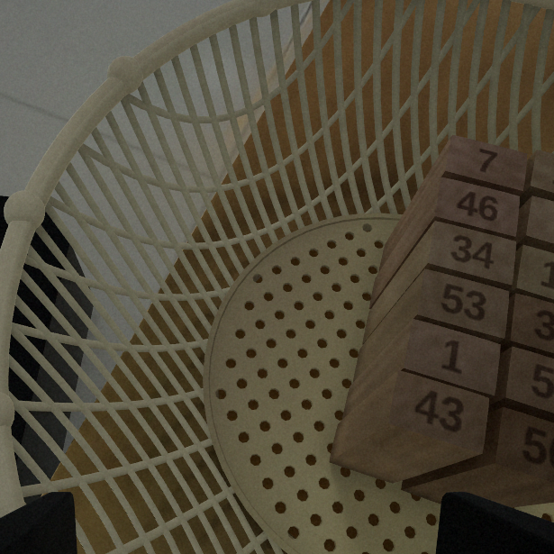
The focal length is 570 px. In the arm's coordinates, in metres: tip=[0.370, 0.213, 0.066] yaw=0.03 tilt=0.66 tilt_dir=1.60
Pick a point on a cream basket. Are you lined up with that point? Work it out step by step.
Cream basket: at (302, 339)
Going straight down, the gripper lands at: (221, 544)
Offset right in the image ≈ 0.030 m
Offset up in the image ≈ 0.068 m
Image right, in the arm's axes = (cos(yaw), sin(yaw)) = (cos(0.03), sin(0.03)) = (1.000, 0.030)
Image up, in the arm's axes = (-sin(yaw), cos(yaw)) = (-0.030, 1.000)
Move = offset right · image right + offset up · image up = 0.030 · (1.000, 0.030) + 0.068 · (-0.030, 1.000) = (0.028, 0.069) m
Goal = tip + move = (0.370, 0.213) + (0.028, 0.069) = (0.398, 0.282) m
Length of the move = √(0.028² + 0.069²) = 0.074 m
Lined up (within 0.02 m)? 0.074 ≥ 0.02, so no
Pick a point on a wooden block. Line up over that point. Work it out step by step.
Wooden block: at (431, 436)
Going straight down, the gripper lands at: (221, 544)
Offset right in the image ≈ 0.045 m
Offset up in the image ≈ 0.022 m
Image right, in the arm's axes = (cos(yaw), sin(yaw)) = (cos(0.03), sin(0.03)) = (1.000, 0.030)
Image up, in the arm's axes = (-sin(yaw), cos(yaw)) = (-0.030, 1.000)
Move = offset right · image right + offset up · image up = 0.045 · (1.000, 0.030) + 0.022 · (-0.030, 1.000) = (0.044, 0.023) m
Goal = tip + move = (0.370, 0.213) + (0.044, 0.023) = (0.414, 0.236) m
Length of the move = √(0.044² + 0.023²) = 0.050 m
Lined up before moving (within 0.02 m)? 0.050 ≥ 0.02, so no
